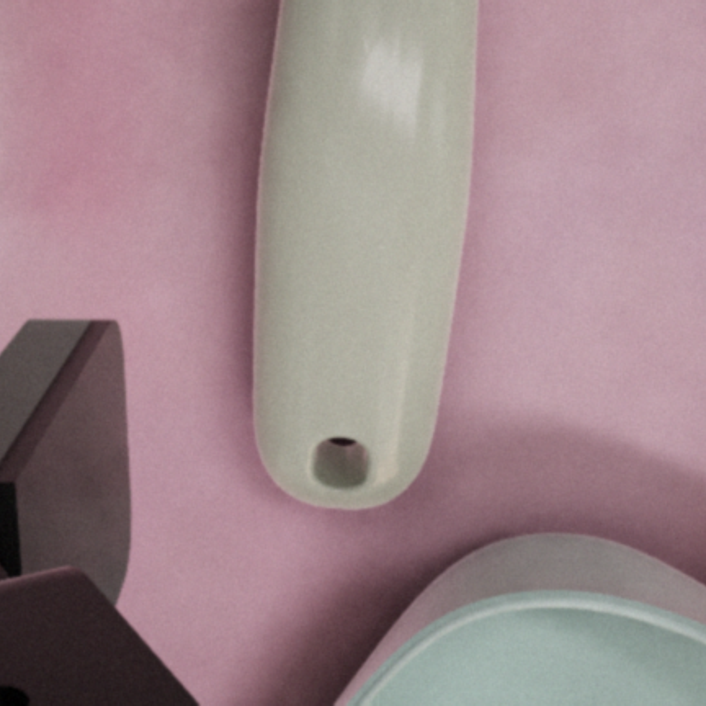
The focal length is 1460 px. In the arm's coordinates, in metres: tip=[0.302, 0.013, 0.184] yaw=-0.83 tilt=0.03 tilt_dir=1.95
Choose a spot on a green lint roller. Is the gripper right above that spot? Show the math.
Green lint roller: pixel (383, 350)
Going straight down, the gripper lands at: (462, 186)
Error right in the image ~ -0.012 m
Error up in the image ~ -0.019 m
Image right, in the arm's axes = (cos(yaw), sin(yaw)) = (cos(-0.83), sin(-0.83)) = (0.675, -0.738)
Image up, in the arm's axes = (-sin(yaw), cos(yaw)) = (0.738, 0.675)
Move = error right * image right + error up * image up = -0.012 * (0.675, -0.738) + (-0.019) * (0.738, 0.675) = (-0.022, -0.004) m
New position = tip + move = (0.302, 0.013) + (-0.022, -0.004) = (0.280, 0.009) m
Length of the move = sqrt((-0.022)**2 + (-0.004)**2) = 0.022 m
Lined up (within 0.02 m)? 0.022 >= 0.02, so no
